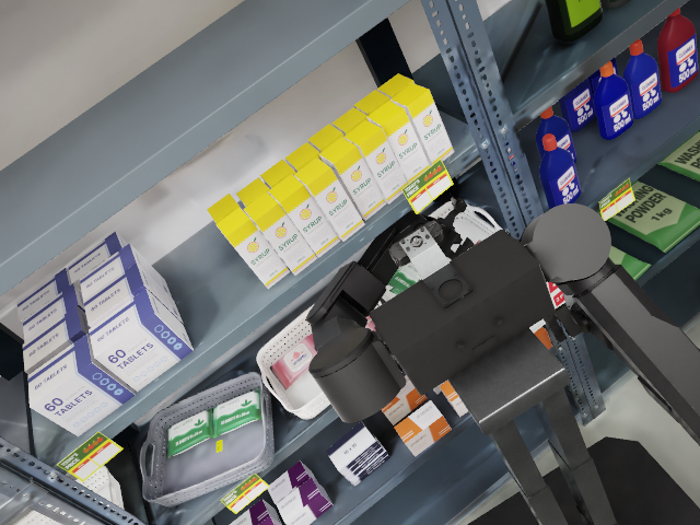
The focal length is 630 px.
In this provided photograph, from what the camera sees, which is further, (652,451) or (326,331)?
(652,451)

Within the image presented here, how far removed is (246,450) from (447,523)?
83.5cm

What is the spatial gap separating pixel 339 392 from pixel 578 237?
442 mm

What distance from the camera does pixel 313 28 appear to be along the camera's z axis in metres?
1.087

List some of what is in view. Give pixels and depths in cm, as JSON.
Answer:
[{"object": "blue cleaner bottle", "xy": [614, 104], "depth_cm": 163.7}, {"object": "supplement carton", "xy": [71, 386], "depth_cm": 116.7}, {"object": "medicine carton", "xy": [280, 232], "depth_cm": 122.2}, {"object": "grey plastic basket", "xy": [212, 468], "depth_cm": 153.5}]

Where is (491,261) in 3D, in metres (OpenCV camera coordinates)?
(0.222, -0.001, 0.982)

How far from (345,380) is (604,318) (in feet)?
1.364

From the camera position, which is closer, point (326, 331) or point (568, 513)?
point (326, 331)

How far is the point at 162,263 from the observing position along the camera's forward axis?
60.66 inches

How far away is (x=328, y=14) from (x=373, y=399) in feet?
2.177

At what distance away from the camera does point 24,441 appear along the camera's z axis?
4.285 ft

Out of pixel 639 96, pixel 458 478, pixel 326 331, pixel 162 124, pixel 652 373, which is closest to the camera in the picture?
pixel 652 373

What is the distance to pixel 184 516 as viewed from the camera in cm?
147.9

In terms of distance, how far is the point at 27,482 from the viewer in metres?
1.209

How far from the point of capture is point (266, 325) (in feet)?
5.925

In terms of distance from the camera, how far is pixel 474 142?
4.360 ft

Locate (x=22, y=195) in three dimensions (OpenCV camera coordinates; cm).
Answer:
(-60.1, -12.3, 115.2)

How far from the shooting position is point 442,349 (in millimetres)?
967
